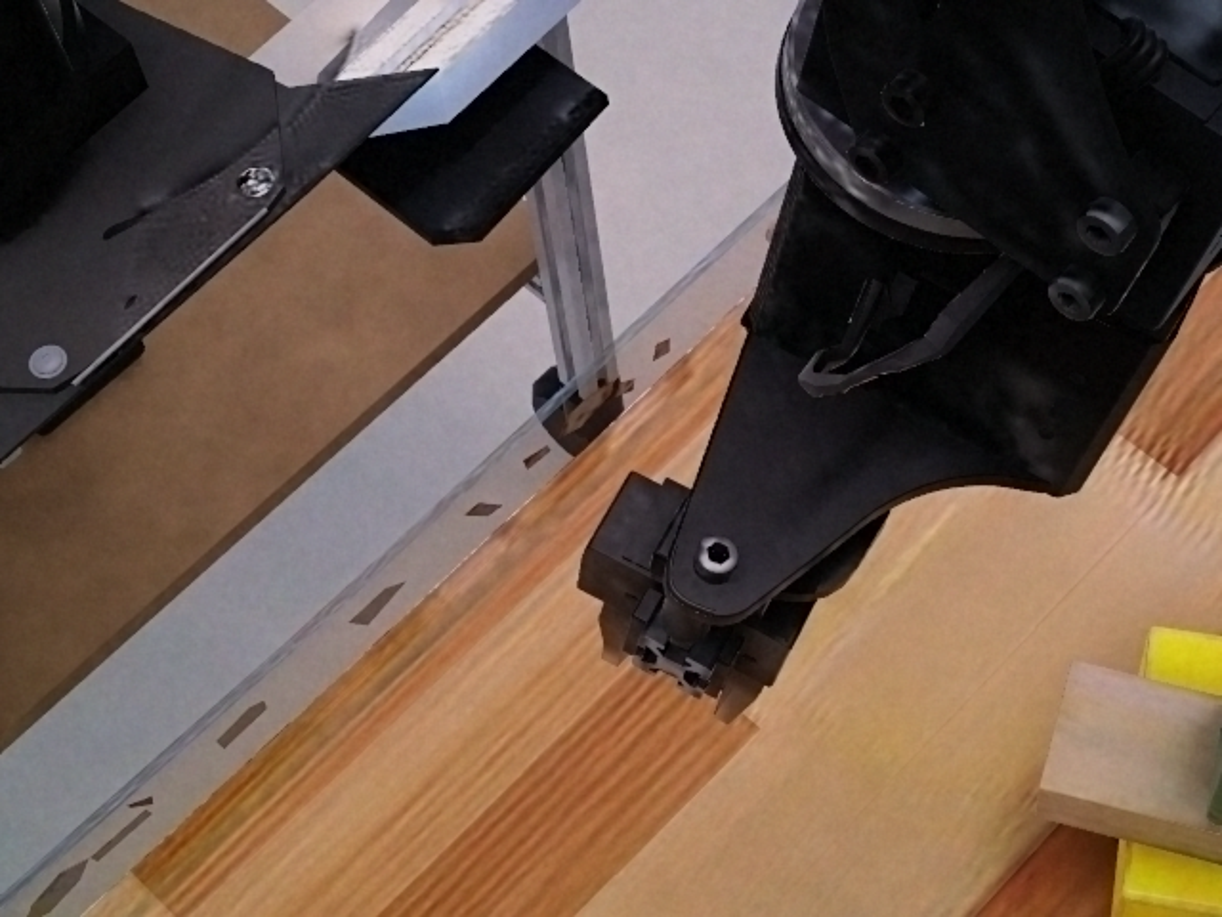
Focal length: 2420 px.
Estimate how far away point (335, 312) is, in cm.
102.5
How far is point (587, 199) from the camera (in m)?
0.98
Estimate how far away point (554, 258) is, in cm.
102.4
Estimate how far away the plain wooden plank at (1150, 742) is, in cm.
47.5
